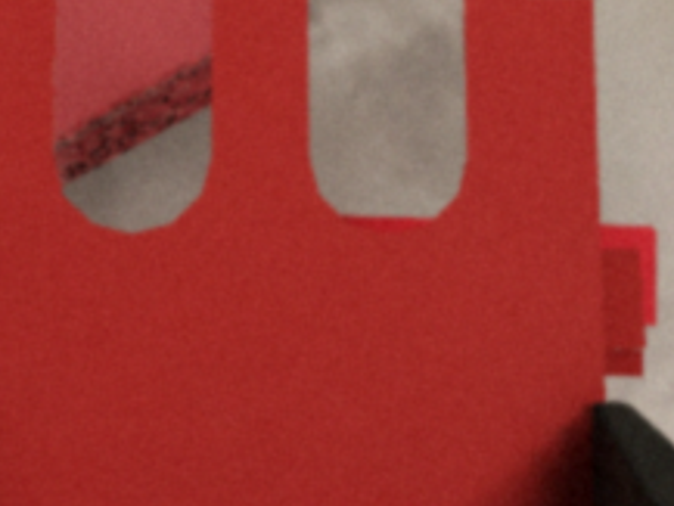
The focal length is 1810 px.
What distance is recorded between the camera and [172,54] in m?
0.200

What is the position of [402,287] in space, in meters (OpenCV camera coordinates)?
(0.005, 0.003, 0.145)

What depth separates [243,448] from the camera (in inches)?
5.63

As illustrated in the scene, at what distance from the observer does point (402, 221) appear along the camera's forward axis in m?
0.197

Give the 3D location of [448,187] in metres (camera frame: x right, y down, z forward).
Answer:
(0.014, -0.008, 0.233)

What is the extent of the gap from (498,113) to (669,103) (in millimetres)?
93

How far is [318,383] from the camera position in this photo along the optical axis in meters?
0.144

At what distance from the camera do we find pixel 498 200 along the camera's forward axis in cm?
14.7

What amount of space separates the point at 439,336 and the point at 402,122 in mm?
92

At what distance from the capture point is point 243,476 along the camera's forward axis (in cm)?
14.3

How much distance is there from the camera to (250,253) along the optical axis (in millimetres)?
145

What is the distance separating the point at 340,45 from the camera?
0.769 feet

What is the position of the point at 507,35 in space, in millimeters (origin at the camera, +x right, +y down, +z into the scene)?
(14, -18, 149)

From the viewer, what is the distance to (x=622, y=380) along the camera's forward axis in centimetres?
23.1
